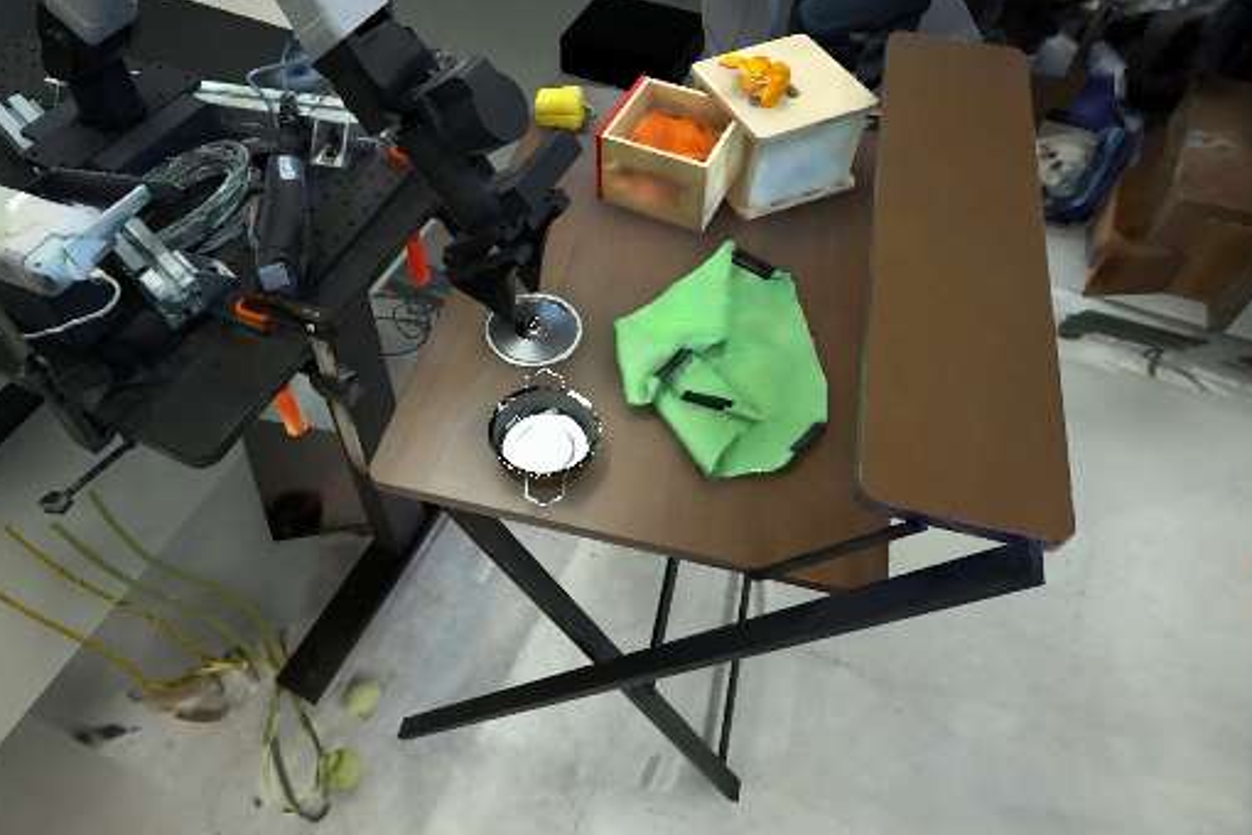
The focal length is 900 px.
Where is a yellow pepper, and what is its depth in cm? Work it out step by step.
Location: (556, 109)
Opposite edges: (535, 108), (596, 108)
Span in the image = 596 - 535 = 61 px
Actual span: about 7.4 cm
Distance from the camera = focal length * actual span / span in the image = 900 * 7.4 / 61 = 109.2 cm
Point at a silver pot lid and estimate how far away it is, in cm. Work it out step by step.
Location: (560, 322)
Opposite edges: (484, 330), (581, 330)
Span in the image = 581 - 484 = 97 px
Actual span: about 9.7 cm
Distance from the camera = focal length * actual span / span in the image = 900 * 9.7 / 97 = 90.0 cm
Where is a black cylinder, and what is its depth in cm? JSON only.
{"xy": [285, 236], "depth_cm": 87.2}
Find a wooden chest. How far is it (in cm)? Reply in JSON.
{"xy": [791, 148], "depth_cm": 95.6}
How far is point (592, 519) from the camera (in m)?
0.770
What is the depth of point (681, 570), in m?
1.522
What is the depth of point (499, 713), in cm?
112.1
